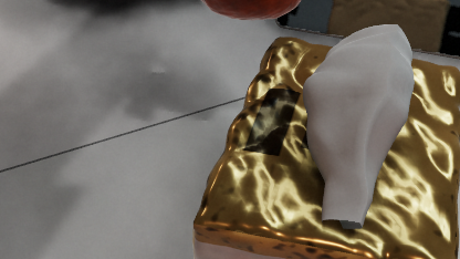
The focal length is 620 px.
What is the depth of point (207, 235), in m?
0.227
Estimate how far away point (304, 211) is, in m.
0.232
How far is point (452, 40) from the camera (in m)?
0.423
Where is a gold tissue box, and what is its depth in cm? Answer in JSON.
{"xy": [357, 221], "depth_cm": 21.9}
